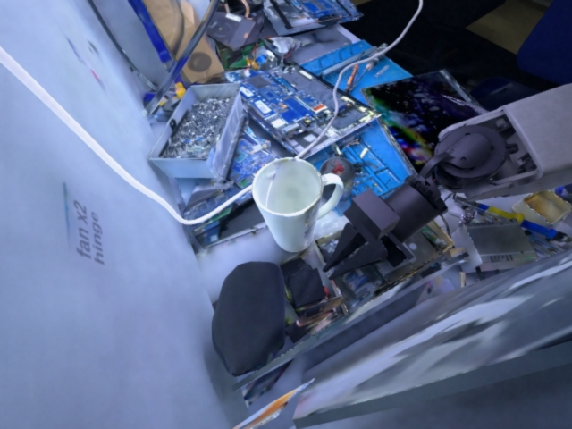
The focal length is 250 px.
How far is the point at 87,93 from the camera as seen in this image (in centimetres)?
31.2

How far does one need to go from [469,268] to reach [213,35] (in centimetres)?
73.7

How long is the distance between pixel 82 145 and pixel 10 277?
16.9 cm

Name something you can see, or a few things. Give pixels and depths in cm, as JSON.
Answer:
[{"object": "grey screw tray", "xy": [231, 115], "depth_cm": 49.8}, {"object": "black pouch", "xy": [237, 308], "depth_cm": 27.4}, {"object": "white patterned mug", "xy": [295, 198], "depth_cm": 40.4}]

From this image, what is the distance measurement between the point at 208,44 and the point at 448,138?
606 mm

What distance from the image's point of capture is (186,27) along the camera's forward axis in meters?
0.580

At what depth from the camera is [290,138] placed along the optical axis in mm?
504

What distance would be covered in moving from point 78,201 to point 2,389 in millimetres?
132

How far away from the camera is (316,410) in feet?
0.440

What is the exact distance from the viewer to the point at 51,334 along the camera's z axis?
0.118m

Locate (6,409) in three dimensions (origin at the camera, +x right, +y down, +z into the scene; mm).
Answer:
(-98, 69, 89)

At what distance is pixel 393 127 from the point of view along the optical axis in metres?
0.533

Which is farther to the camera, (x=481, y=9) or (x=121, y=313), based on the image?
(x=481, y=9)

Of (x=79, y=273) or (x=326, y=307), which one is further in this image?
(x=326, y=307)

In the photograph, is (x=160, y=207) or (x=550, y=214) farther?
(x=550, y=214)

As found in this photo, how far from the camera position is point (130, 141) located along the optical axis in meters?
0.395

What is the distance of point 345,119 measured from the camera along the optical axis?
529 millimetres

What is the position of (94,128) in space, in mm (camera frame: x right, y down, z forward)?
(-214, -96, 282)
